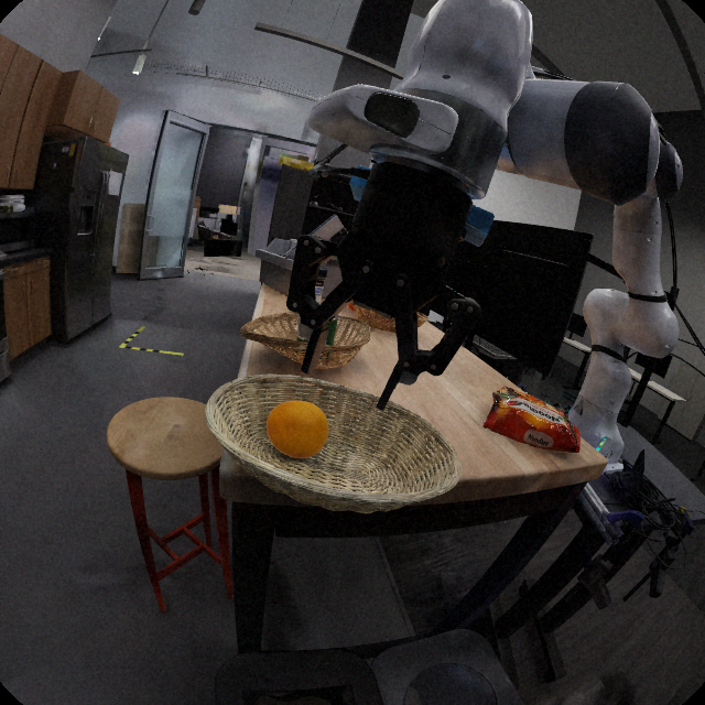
Of the two, the orange fruit at pixel (305, 422) and the brown basket at pixel (283, 344), the farther is the brown basket.
Taking depth into account, the pale yellow basket at pixel (410, 444) and the orange fruit at pixel (305, 422) are 11.7 centimeters apart.
The distance from the camera to the stool at pixel (175, 445) comes out to 68.1 centimeters.
Between the orange noodle bag at pixel (561, 433) and the pale yellow basket at pixel (410, 444), the one more in the foreground is the pale yellow basket.
Comparing pixel (528, 85) with pixel (210, 606), the nearer to the camera is pixel (528, 85).
The 3D distance between pixel (599, 109) and the orange noodle bag at pixel (561, 433) comes to 43.2 centimeters.
Pixel (613, 323) and pixel (253, 513) differ in depth, and the closer of them is pixel (253, 513).
Seen from the camera, pixel (603, 365) lies further off than pixel (599, 109) by about 42.7 centimeters.
